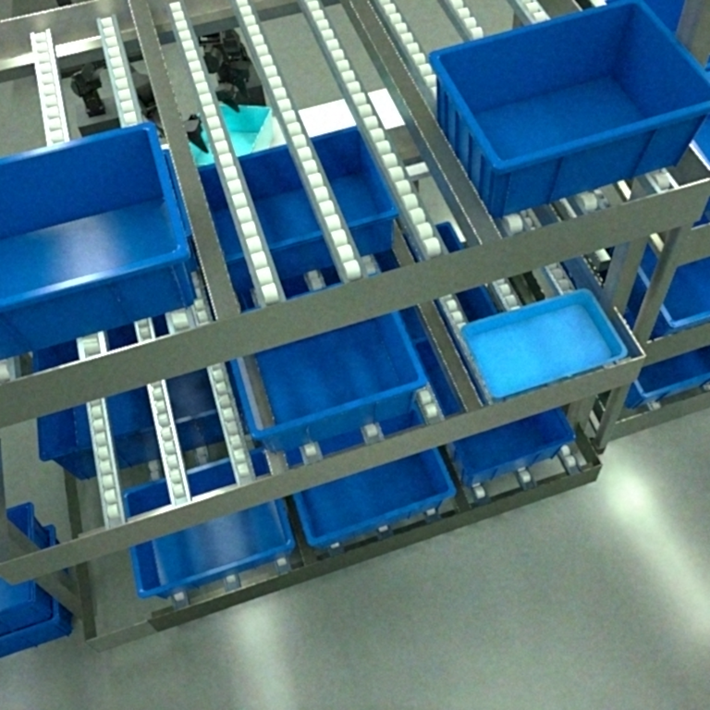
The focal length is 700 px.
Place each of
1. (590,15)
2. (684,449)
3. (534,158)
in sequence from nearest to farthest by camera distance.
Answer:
(534,158)
(590,15)
(684,449)

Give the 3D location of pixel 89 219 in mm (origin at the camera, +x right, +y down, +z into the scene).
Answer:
(-462, -235, 1214)

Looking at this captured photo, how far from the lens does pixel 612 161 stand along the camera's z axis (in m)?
1.149

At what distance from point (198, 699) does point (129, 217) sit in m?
1.309

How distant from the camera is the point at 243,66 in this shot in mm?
2113

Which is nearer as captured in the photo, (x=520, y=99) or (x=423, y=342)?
(x=520, y=99)

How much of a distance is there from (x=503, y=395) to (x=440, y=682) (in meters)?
0.826

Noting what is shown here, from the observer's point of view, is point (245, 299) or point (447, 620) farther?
point (245, 299)

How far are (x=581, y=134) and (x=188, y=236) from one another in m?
0.882

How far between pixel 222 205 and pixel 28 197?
731mm

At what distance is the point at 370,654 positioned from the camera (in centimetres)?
187.9

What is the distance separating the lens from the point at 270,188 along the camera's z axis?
1839 millimetres

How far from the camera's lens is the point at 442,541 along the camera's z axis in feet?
6.755

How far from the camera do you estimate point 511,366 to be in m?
1.601

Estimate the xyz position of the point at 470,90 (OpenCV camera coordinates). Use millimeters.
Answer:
(208, -478, 1261)

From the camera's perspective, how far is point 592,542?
6.630 ft

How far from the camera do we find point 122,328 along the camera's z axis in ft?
6.875
